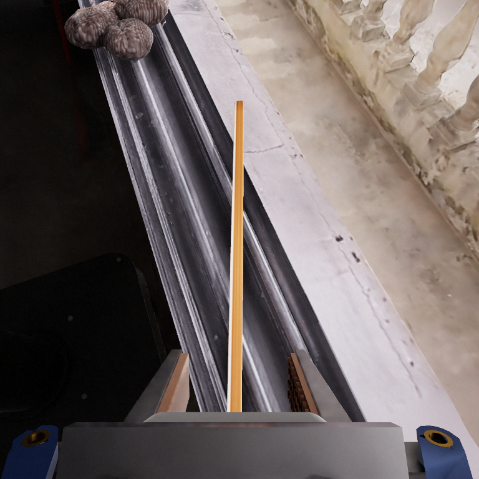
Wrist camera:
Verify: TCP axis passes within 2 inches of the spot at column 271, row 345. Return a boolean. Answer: True
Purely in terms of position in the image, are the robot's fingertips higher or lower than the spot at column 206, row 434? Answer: Higher
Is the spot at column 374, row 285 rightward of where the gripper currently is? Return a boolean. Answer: True
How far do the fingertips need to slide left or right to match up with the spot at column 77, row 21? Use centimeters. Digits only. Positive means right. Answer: -12
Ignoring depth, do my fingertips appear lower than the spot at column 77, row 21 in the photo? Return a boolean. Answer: True
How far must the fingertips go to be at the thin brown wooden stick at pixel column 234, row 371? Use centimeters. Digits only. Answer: 4
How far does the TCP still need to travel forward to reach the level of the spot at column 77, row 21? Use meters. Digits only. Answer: 0.13
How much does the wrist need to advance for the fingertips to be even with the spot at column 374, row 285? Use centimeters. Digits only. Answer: 10
